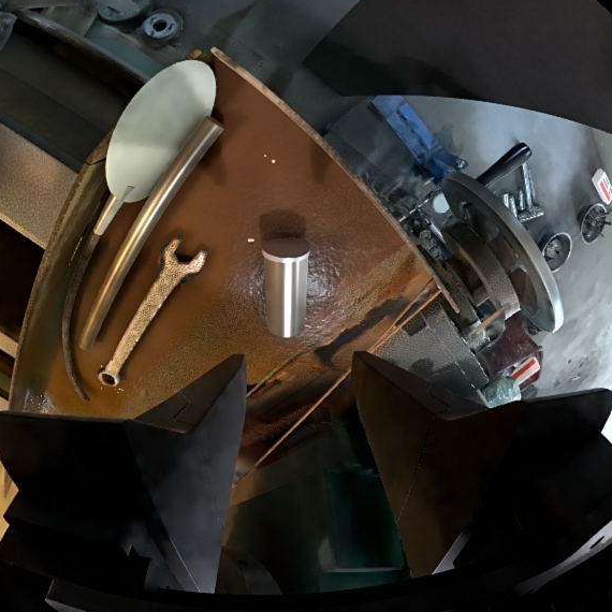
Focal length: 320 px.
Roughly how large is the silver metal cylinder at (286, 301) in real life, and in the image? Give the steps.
True span ≈ 4.8 cm
Opposite edges: (286, 238), (286, 337)
Span in pixels = 337 - 238 = 99 px
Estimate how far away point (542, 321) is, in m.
0.222
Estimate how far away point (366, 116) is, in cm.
68.2
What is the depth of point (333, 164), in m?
0.121
